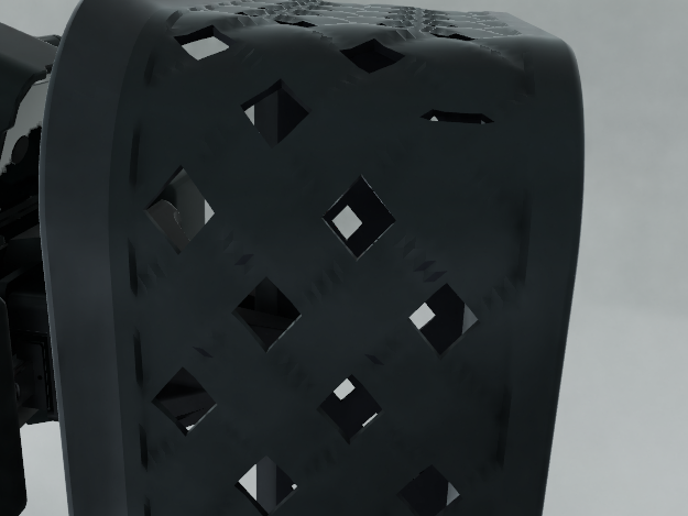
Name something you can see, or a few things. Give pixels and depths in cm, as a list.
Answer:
- black basket [450, 404]: 10.4 cm

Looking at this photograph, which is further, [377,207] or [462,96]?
[377,207]

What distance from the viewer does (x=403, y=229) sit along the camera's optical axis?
0.322 feet

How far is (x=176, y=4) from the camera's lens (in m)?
0.123

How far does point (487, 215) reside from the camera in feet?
0.321

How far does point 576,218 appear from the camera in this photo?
98 mm

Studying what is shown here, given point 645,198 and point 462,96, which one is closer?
point 462,96

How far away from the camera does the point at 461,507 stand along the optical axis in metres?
0.109

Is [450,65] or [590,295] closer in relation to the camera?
[450,65]

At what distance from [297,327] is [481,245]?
0.023 m

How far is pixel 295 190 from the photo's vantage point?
3.84 inches

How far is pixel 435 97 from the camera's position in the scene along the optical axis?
102mm

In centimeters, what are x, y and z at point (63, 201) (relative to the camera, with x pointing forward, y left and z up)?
(9.5, 3.2, 0.6)

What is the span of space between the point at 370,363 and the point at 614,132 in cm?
23.3

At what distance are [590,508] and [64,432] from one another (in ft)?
0.975

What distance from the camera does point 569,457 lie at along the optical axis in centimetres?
35.2

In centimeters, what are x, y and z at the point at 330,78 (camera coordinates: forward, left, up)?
(10.3, 0.2, 2.1)
